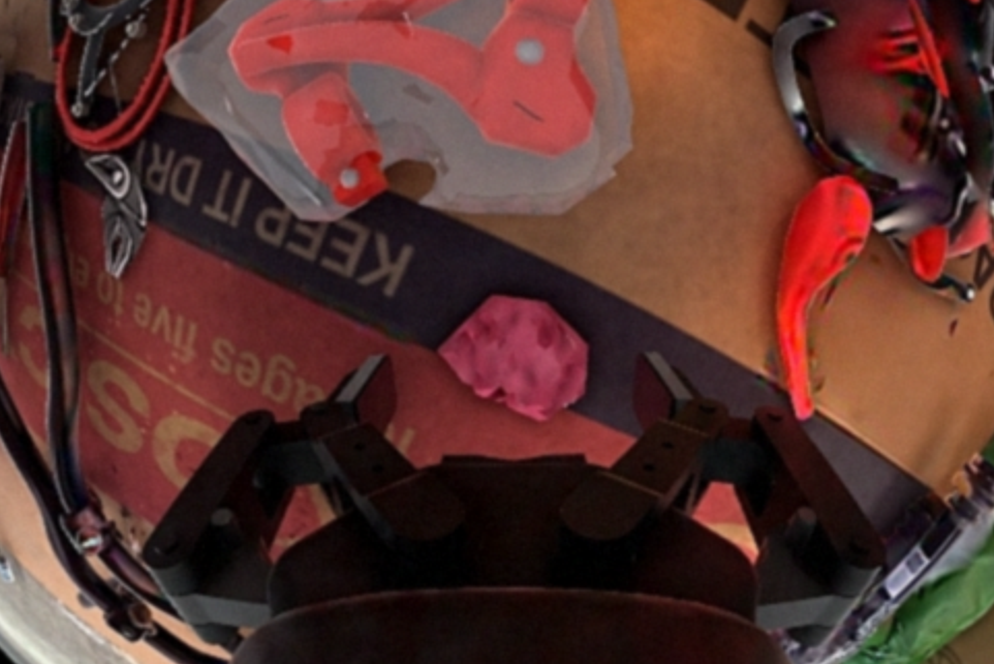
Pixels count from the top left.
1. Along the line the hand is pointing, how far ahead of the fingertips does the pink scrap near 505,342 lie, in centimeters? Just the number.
1.5
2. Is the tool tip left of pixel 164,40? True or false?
false
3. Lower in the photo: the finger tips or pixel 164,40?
the finger tips
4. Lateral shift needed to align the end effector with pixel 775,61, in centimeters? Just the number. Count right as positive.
+10.7
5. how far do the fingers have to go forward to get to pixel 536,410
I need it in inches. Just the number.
0.6
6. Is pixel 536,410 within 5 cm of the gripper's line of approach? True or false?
true
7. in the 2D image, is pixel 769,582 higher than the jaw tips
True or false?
false
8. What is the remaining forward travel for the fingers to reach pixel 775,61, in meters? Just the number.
0.020
